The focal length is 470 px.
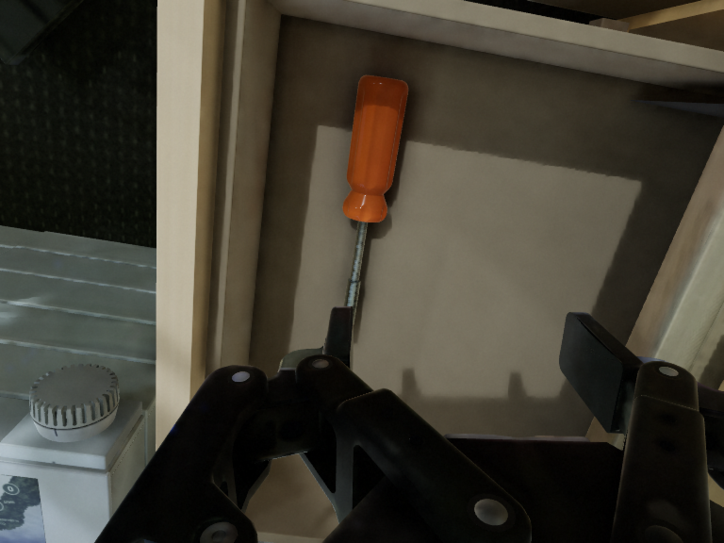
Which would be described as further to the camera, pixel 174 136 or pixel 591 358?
pixel 174 136

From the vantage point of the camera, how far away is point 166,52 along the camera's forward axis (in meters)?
0.19

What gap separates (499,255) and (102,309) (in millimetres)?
458

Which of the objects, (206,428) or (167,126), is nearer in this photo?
(206,428)

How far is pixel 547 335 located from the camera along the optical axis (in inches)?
14.44

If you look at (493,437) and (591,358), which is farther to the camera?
(591,358)

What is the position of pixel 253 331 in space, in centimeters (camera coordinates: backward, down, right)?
(-36.4, 4.6, -8.3)

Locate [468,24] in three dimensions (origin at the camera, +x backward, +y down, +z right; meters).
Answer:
(-0.206, -0.108, 0.047)

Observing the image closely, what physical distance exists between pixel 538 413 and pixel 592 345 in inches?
11.12

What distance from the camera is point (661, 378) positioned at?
11.2cm

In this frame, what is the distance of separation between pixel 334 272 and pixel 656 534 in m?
0.29

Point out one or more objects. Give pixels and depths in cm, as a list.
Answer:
- orange screwdriver (376, 91): 27.5 cm

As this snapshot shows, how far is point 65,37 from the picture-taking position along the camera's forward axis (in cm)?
77.4

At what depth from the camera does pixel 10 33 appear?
71.2 cm

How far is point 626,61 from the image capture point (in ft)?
0.76

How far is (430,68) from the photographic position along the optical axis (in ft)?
0.98

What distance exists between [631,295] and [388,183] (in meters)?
0.21

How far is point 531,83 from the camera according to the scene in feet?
0.99
